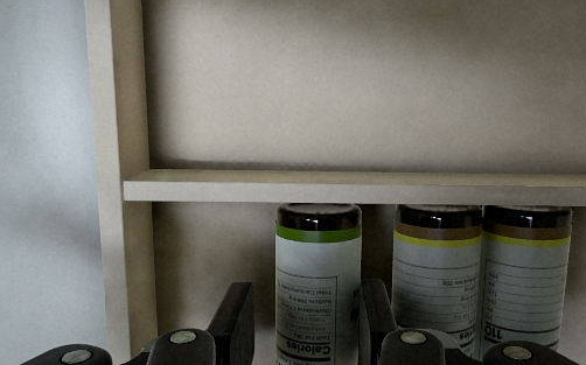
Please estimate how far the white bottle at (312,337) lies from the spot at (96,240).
7.4 cm

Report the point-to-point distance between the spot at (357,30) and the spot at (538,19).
5.0 cm

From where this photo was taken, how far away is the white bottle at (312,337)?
14.0 cm

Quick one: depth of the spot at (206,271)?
16.3 cm

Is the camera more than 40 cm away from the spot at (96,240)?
No

